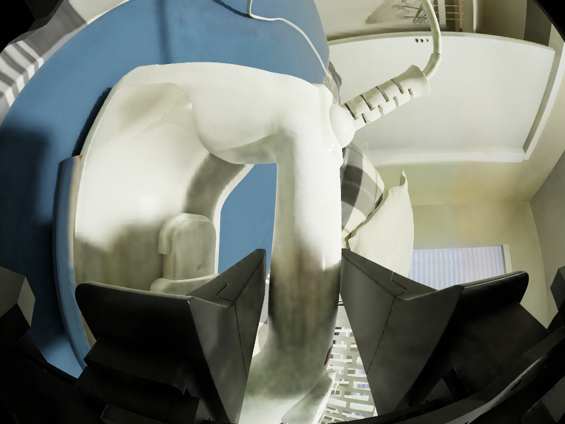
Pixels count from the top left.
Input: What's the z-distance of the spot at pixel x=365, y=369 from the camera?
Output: 6.8 centimeters
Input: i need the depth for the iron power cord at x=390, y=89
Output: 8.0 centimeters
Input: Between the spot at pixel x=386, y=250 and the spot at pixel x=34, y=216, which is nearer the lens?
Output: The spot at pixel x=34, y=216
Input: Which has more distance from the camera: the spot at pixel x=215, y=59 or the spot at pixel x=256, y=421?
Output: The spot at pixel x=215, y=59
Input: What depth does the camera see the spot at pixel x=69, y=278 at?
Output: 7.5 centimeters
